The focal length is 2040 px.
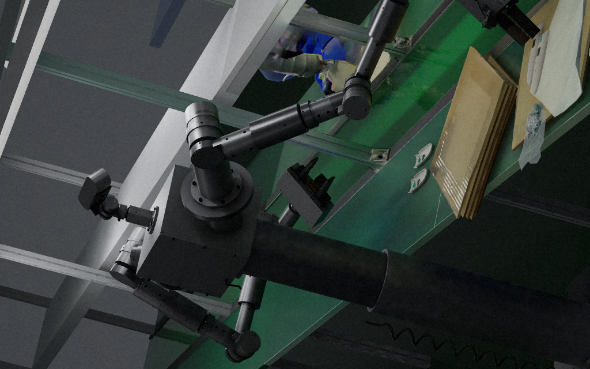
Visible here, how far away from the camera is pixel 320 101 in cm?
436.3

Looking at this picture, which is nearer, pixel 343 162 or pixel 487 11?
pixel 487 11

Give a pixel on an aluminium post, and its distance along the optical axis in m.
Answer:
[78, 71], 5.382 m

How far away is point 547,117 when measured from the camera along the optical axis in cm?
409.3

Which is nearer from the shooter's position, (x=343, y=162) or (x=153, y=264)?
(x=153, y=264)

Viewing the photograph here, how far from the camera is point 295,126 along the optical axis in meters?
4.364

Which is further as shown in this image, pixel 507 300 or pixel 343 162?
pixel 343 162

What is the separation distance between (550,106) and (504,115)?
14.02 inches

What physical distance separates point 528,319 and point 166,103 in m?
1.190

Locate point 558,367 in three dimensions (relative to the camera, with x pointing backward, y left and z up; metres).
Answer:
(-5.177, -0.669, -0.465)

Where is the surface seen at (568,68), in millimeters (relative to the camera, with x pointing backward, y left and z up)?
(-4022, -541, 228)

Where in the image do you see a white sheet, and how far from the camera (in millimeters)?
(563,85), 4029 millimeters

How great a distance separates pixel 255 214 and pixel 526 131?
805mm

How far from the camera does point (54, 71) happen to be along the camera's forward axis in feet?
17.650

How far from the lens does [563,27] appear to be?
4.138m

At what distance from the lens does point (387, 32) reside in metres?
4.320

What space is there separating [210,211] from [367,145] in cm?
135.3

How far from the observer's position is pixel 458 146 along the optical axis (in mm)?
4608

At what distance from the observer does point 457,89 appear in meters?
4.763
